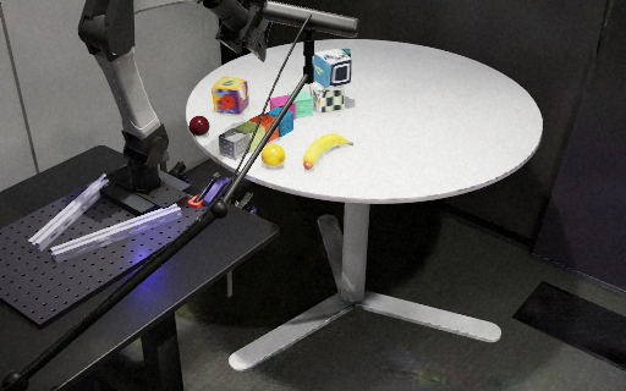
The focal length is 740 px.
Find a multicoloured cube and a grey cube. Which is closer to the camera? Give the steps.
Multicoloured cube: at (224, 97), depth ≈ 200.2 cm
Grey cube: at (234, 147), depth ≈ 180.4 cm
Comparison: 180.4 < 200.2
Closer to the camera: grey cube
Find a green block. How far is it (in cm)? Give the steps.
Pixel: (306, 104)
Edges: (303, 90), (303, 116)
Apparent size = 116 - 90 = 26 px
True size ≈ 7.5 cm
Depth = focal length × true size / apparent size = 740 × 7.5 / 26 = 213.5 cm
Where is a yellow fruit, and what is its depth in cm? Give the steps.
Pixel: (269, 158)
Edges: (273, 144), (273, 167)
Apparent size = 167 - 144 = 23 px
True size ≈ 5.6 cm
Depth = focal length × true size / apparent size = 740 × 5.6 / 23 = 180.2 cm
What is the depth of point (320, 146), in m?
1.83
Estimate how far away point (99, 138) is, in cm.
271.4
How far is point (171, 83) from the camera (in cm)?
291.5
